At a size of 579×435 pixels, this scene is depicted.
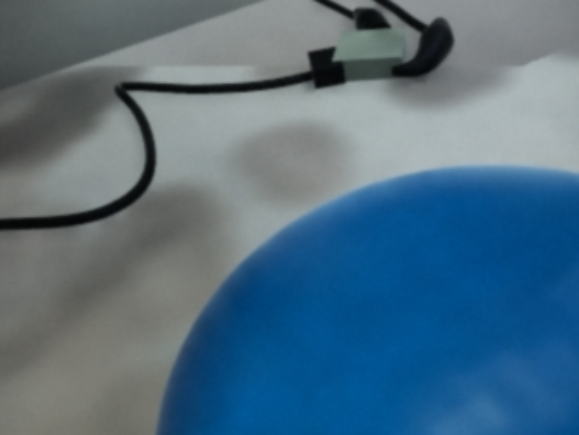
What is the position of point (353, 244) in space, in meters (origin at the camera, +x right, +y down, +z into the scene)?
(0.016, 0.007, 0.172)

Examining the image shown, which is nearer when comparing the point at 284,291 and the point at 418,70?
the point at 284,291

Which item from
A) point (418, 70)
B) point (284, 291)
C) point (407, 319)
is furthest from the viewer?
point (418, 70)

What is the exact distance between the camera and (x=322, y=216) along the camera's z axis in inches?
7.68

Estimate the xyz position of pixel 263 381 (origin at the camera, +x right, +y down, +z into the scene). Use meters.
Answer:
(-0.006, 0.035, 0.152)

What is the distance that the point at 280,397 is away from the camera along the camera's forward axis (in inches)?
5.77

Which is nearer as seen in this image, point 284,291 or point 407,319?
point 407,319

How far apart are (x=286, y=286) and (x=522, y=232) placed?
2.20 inches

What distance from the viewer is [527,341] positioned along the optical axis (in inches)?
5.37

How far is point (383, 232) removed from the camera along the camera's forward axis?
0.564 feet

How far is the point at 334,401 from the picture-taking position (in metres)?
0.140

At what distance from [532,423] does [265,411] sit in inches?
2.07

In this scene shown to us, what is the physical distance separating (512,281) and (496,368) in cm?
2.2

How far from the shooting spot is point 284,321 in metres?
0.161

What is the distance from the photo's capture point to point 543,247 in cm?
15.5

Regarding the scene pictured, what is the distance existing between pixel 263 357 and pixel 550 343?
0.060 m

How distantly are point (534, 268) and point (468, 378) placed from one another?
0.031 metres

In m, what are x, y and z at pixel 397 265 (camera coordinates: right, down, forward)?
(0.024, 0.011, 0.159)

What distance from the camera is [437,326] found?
143mm

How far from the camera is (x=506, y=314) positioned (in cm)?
14.2

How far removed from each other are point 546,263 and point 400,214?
3.9 centimetres

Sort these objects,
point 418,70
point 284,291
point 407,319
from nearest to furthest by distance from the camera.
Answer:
point 407,319, point 284,291, point 418,70
